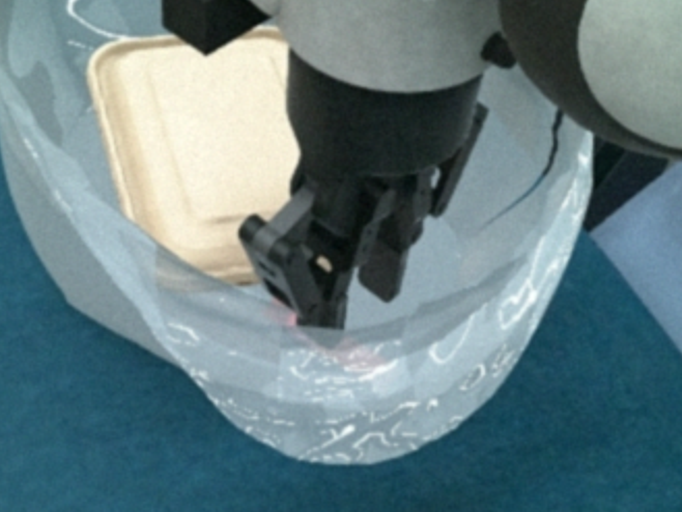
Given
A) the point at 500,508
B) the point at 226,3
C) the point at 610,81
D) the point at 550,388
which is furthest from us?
the point at 550,388

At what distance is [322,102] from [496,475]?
215 mm

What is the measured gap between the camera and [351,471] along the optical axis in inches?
21.49

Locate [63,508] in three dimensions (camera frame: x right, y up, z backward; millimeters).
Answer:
(-122, -111, -512)

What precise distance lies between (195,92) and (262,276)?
163 millimetres

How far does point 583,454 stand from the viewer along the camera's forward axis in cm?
57.1

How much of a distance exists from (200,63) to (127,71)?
0.039 m

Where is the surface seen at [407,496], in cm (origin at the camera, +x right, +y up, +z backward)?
(3.1, -11.1, -54.2)

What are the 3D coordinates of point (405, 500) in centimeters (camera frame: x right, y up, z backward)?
(3.0, -11.2, -54.0)

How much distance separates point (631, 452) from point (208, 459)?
8.08 inches

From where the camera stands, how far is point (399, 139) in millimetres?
439

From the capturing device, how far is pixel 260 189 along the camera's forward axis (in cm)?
58.5

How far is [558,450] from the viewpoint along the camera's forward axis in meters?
0.570

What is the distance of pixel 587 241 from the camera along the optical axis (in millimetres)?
663

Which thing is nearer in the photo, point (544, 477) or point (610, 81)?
point (610, 81)

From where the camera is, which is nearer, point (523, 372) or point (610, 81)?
point (610, 81)

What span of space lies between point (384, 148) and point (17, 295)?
23.4cm

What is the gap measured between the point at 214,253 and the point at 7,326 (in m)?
0.109

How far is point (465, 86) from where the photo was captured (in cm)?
43.5

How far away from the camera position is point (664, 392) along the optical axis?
60.2 cm

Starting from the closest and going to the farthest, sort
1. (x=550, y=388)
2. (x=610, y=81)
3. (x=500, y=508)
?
(x=610, y=81) < (x=500, y=508) < (x=550, y=388)

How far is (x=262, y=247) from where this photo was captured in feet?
1.524
